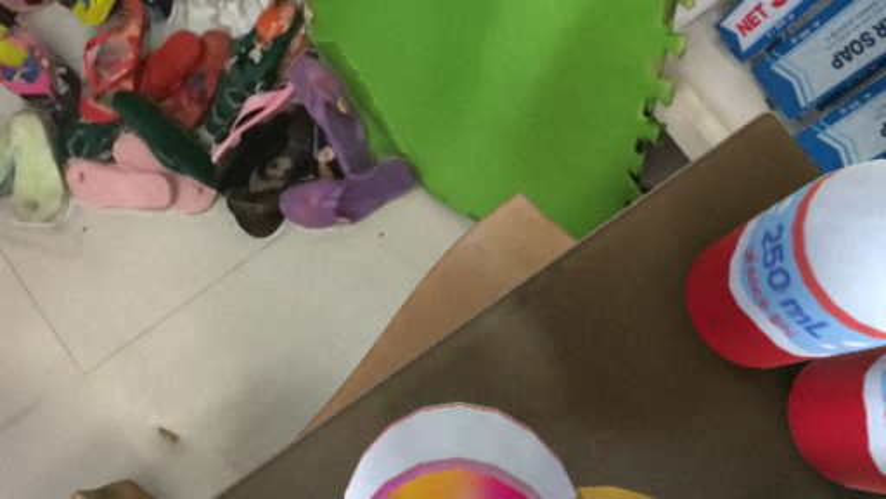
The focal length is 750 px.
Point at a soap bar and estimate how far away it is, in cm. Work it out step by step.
Position in the image: (817, 71)
Edges: (807, 22), (851, 79)
Span in pixels = √((851 - 807)² + (79 - 22)²) = 72 px
Physical span ≈ 6.5 cm
Depth = focal length × physical span / span in pixels = 750 × 6.5 / 72 = 67.7 cm
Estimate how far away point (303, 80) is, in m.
1.19
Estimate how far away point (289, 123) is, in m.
1.22
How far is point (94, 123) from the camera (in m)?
1.24
